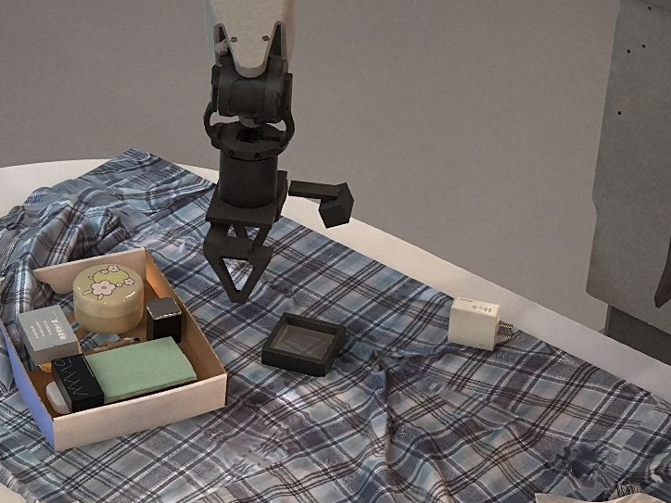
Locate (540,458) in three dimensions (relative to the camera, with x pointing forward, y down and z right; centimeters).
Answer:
(189.0, 20.4, 20.2)

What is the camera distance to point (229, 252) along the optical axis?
6.064 feet

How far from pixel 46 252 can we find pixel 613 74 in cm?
64.4

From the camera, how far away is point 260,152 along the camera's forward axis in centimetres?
183.0

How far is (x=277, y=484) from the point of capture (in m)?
1.837

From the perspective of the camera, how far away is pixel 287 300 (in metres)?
2.081

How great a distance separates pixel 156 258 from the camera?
213.9 centimetres

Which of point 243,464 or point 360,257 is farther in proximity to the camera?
point 360,257

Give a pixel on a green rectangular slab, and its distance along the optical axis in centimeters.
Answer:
(145,360), 195.0 centimeters

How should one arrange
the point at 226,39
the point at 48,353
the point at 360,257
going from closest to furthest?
the point at 226,39, the point at 48,353, the point at 360,257

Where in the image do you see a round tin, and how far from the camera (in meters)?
[100, 328], 2.009 meters

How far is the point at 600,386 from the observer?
198.7 centimetres

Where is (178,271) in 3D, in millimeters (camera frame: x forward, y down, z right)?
(2125, 23, -175)

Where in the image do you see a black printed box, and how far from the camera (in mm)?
(76, 367), 1916 mm

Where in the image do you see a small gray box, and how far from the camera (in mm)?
(50, 334), 1946 mm

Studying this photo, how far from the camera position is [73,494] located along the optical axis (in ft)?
5.969

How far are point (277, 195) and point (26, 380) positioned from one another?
31.1 cm

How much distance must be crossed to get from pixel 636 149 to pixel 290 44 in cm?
44.1

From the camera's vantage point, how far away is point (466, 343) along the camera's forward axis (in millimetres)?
2034

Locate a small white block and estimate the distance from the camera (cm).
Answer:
(485, 317), 200.8 cm

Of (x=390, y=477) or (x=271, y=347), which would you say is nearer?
(x=390, y=477)

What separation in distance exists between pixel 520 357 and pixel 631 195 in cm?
23.9
